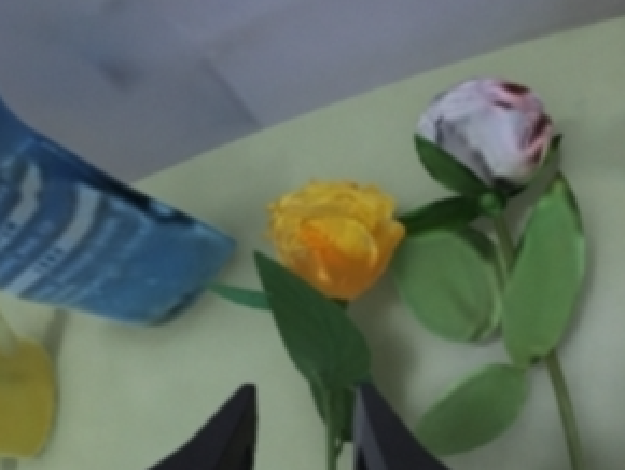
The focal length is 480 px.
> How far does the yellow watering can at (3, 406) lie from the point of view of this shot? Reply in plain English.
The depth is 9.9 inches.
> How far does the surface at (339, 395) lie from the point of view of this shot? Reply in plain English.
The depth is 6.7 inches.
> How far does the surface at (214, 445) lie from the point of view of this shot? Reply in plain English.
The depth is 2.9 inches.
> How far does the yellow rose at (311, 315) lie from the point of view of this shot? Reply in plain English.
The depth is 6.2 inches.
